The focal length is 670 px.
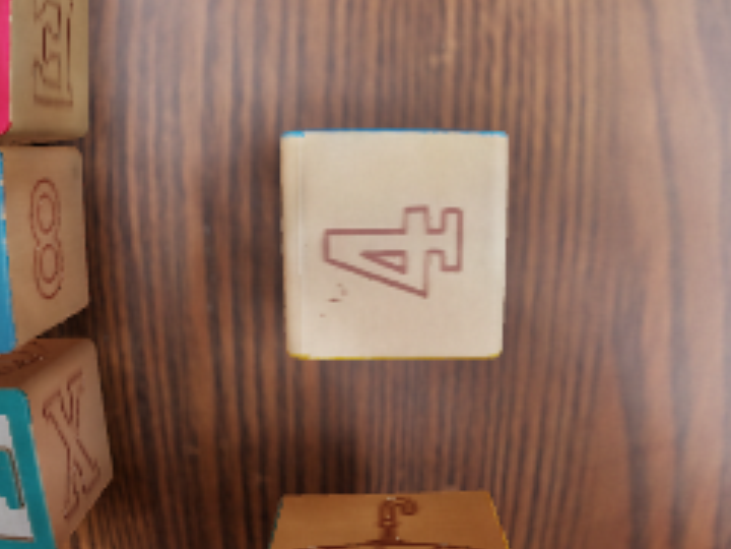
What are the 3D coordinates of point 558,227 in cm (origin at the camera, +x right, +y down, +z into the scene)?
(3.4, -0.9, 11.7)

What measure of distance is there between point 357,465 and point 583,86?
81 millimetres

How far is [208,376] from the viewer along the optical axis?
12.1 cm

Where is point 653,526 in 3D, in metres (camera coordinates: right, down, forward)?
(0.062, 0.052, 0.128)

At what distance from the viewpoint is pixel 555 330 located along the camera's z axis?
12.0 centimetres

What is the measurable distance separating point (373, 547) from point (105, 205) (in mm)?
77

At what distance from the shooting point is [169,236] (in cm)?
11.7

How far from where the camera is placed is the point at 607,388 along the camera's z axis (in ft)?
0.401

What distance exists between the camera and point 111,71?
0.111 metres

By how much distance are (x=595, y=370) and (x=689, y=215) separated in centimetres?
3.5

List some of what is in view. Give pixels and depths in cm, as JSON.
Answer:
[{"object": "alphabet block", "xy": [41, 407], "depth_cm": 9.4}]

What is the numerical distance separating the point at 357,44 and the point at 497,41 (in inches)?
0.95

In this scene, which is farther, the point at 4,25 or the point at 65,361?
the point at 65,361

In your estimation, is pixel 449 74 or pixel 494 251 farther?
pixel 449 74

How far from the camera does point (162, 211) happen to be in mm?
116

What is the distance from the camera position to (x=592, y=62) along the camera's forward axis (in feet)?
0.368

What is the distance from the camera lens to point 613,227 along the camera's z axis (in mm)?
117
